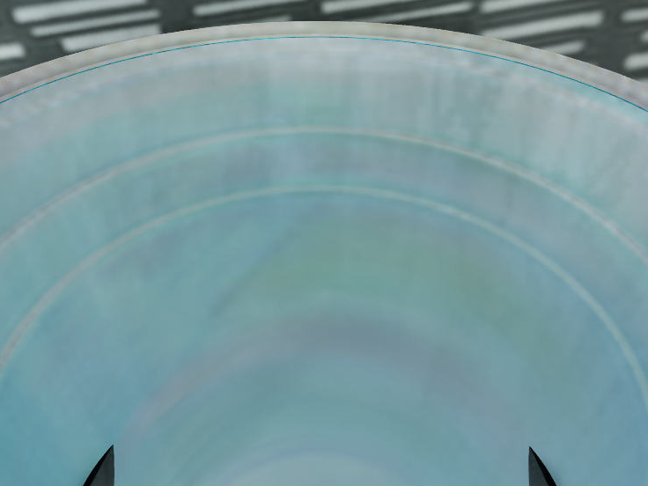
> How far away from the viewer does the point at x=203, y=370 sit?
~11.8 centimeters
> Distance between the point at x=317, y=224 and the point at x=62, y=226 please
~4.5 centimeters
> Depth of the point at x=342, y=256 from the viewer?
~11.3 centimeters
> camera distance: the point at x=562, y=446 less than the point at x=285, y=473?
Yes
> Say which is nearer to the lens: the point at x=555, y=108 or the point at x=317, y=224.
The point at x=555, y=108
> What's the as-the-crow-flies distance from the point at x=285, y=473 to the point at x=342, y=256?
~6.6 centimeters
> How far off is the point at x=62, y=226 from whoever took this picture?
~8.4 centimeters
